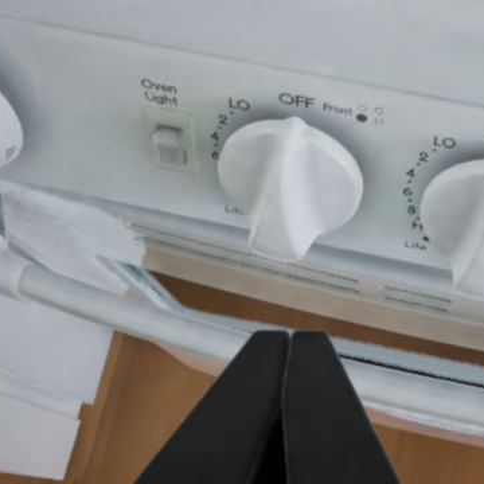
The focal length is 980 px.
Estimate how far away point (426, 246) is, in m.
0.370
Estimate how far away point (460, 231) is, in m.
0.333
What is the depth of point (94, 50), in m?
0.326
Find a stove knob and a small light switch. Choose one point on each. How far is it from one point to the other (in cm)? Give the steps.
Stove knob: at (473, 217), depth ≈ 32.3 cm
Small light switch: at (172, 143), depth ≈ 34.4 cm
Gap across the image ≈ 10.7 cm
Depth gap = 34.4 - 32.3 = 2.1 cm
Distance = sqrt(gap across the image^2 + depth gap^2) = sqrt(10.7^2 + 2.1^2) = 10.9 cm
